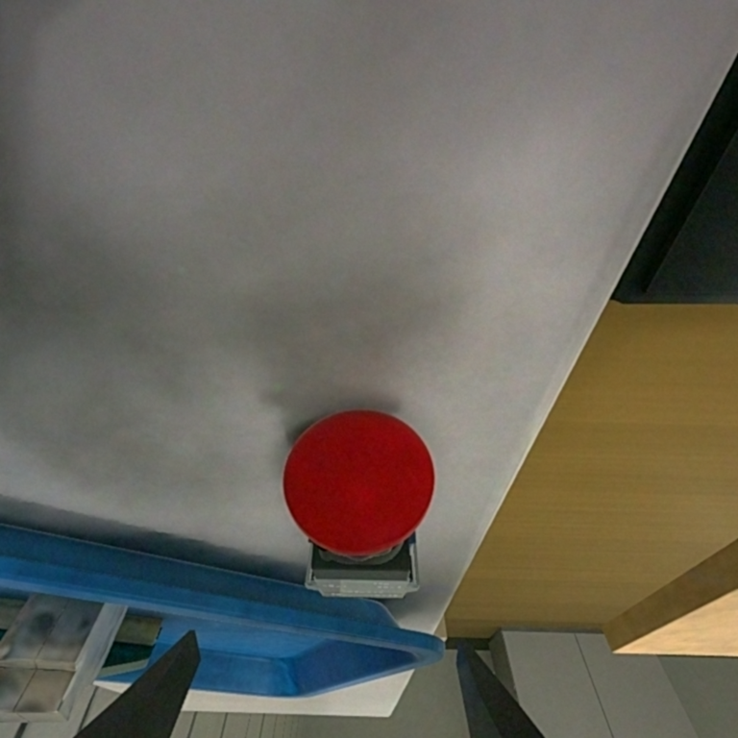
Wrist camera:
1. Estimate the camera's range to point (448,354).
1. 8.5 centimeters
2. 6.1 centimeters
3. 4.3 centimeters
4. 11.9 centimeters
1.
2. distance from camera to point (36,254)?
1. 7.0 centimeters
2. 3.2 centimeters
1.
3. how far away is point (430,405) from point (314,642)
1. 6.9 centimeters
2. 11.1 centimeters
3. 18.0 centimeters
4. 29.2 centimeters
4.
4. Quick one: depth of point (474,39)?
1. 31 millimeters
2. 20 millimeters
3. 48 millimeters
3.
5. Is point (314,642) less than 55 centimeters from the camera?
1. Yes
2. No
1.
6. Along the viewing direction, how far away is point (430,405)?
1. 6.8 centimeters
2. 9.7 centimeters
2.
